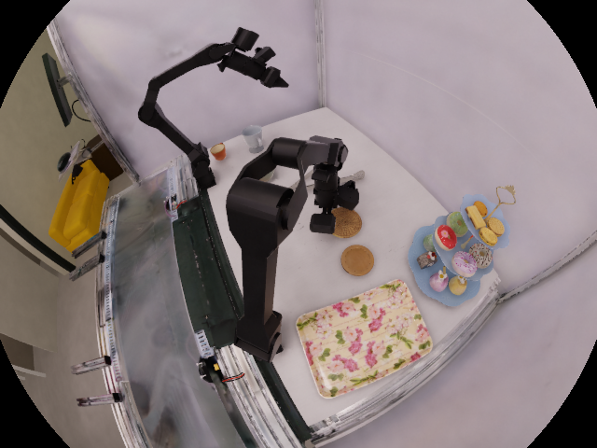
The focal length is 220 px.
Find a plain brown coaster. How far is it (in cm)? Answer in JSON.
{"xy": [360, 265], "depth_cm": 55.9}
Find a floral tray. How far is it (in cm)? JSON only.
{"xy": [362, 321], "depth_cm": 48.0}
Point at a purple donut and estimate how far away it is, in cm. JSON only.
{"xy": [464, 266], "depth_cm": 39.0}
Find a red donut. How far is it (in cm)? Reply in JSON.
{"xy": [451, 240], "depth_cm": 44.0}
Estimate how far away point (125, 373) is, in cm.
40.9
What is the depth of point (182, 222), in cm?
69.7
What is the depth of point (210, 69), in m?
0.71
